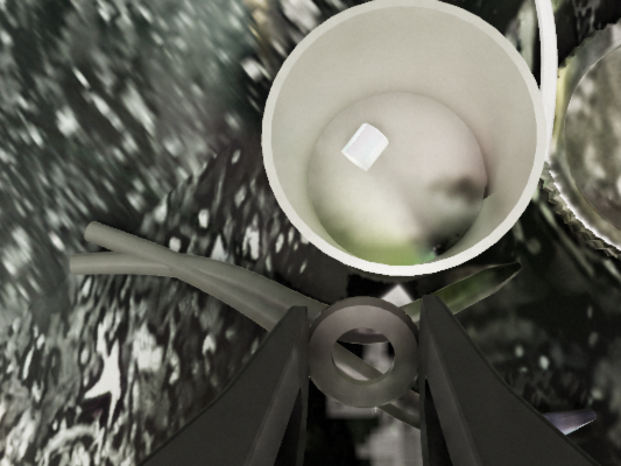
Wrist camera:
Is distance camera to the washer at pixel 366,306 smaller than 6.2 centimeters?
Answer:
nope
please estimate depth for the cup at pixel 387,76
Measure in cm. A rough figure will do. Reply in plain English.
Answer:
It's roughly 18 centimeters from the lens.
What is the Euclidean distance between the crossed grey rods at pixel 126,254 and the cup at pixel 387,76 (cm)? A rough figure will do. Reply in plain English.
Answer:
Around 9 centimeters, point to point.
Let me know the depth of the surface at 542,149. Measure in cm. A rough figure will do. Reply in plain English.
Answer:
Maybe 13 centimeters.
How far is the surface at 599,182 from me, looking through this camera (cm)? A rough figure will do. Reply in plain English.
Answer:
I'd estimate 18 centimeters.
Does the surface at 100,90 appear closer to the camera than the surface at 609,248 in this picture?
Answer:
nope
